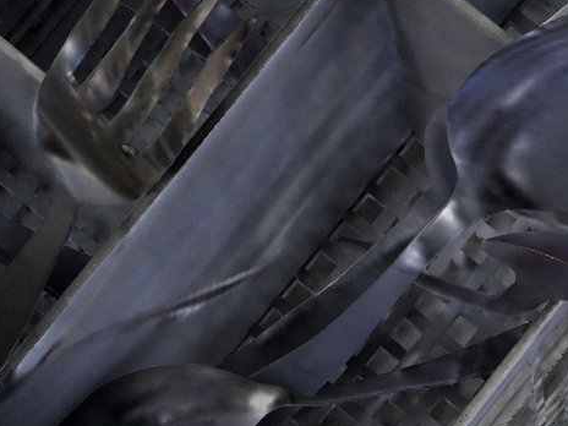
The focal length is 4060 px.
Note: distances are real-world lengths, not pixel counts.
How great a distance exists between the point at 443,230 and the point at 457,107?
0.026 metres

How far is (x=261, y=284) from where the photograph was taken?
821mm

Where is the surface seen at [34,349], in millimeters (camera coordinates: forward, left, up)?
(723, 44, -24)

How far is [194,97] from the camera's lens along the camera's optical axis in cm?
70.2

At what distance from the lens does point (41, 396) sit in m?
0.744

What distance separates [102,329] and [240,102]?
0.052 m

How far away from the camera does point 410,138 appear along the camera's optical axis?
84.2cm

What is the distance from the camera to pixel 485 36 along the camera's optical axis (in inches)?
28.92

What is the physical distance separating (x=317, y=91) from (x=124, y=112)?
2.44 inches

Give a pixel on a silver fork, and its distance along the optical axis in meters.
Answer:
(89, 157), 0.730 meters

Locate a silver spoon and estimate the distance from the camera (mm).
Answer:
(180, 410), 766 mm

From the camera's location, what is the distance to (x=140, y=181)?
28.48 inches

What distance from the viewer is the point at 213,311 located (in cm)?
80.4

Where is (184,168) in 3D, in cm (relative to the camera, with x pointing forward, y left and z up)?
(72.9, 1.8, 0.8)

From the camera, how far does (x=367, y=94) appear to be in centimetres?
79.8

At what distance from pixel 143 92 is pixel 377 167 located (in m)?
0.135
